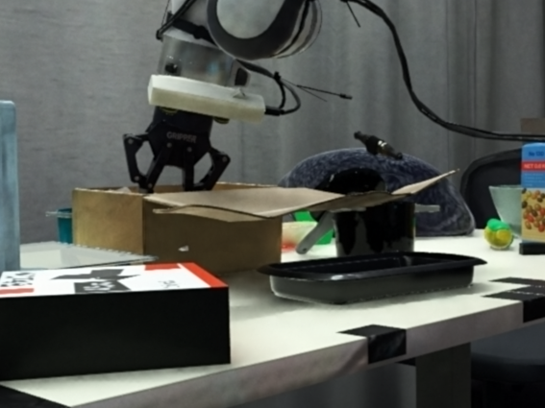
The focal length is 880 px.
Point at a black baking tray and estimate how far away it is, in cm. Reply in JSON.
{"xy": [367, 277], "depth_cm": 86.2}
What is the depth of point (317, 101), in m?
2.37
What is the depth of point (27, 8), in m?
1.76
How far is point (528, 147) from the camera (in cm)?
143.1
